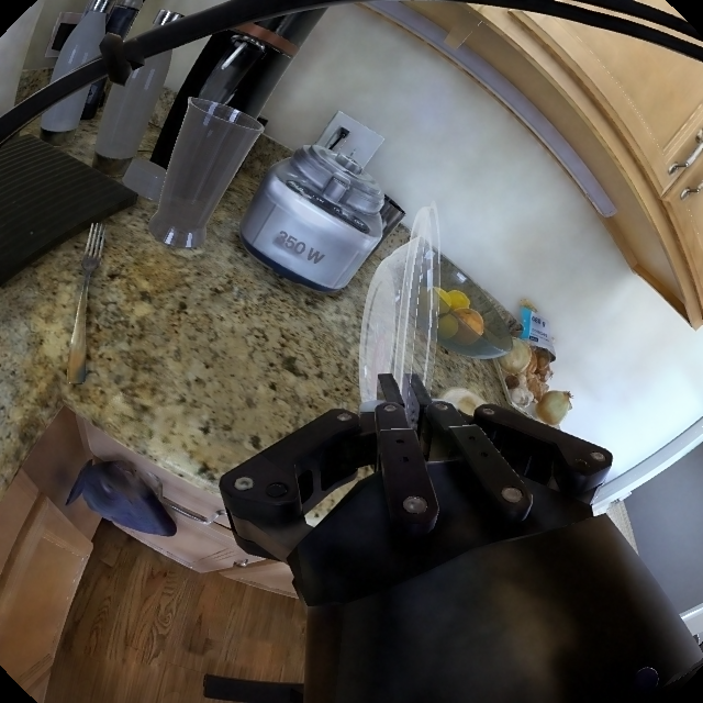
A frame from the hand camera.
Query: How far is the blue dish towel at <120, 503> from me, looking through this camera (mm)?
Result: 315 mm.
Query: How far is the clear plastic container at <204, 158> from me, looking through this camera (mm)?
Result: 291 mm.
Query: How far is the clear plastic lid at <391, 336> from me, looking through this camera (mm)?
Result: 182 mm.
